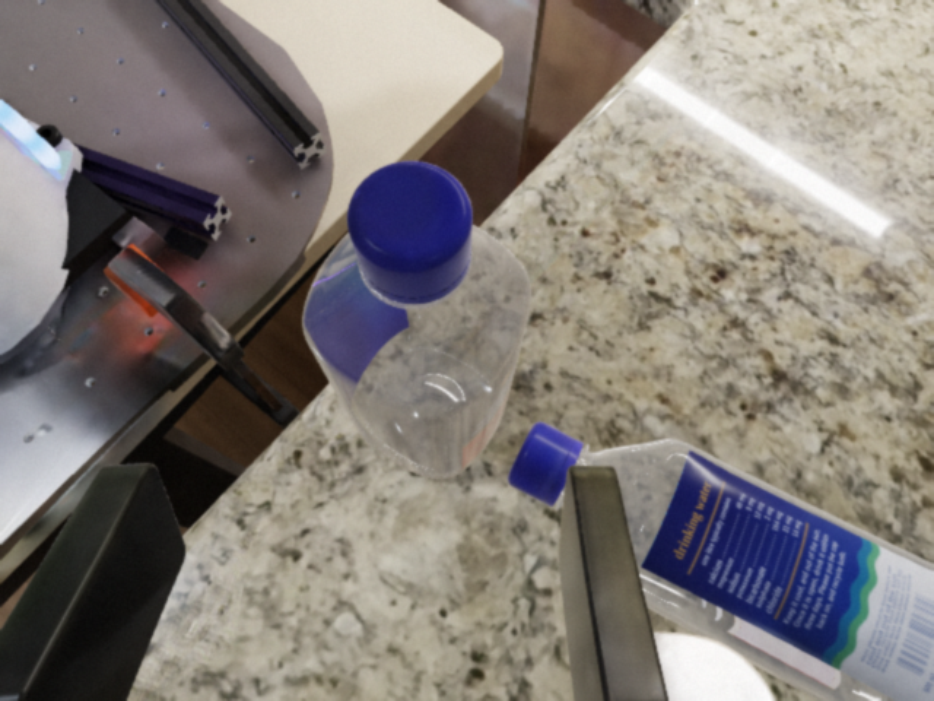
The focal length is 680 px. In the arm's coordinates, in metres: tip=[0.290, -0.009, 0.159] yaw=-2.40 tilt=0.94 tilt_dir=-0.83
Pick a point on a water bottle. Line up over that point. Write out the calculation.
Water bottle: pixel (451, 367)
Spot straight below the gripper: (429, 557)
Offset right in the image ≈ 0.011 m
Offset up in the image ≈ 0.045 m
Image right, in the arm's axes = (cos(yaw), sin(yaw)) = (cos(-2.40), sin(-2.40)) = (-0.737, -0.675)
Image up, in the arm's axes = (-sin(yaw), cos(yaw)) = (0.675, -0.737)
Move = offset right × image right + offset up × image up = 0.011 × (-0.737, -0.675) + 0.045 × (0.675, -0.737) = (0.022, -0.041) m
Target = tip + move = (0.290, -0.009) + (0.022, -0.041) = (0.312, -0.050) m
Distance to move = √(0.022² + (-0.041)²) = 0.047 m
Lined up to begin with (within 0.02 m)? 0.047 ≥ 0.02, so no
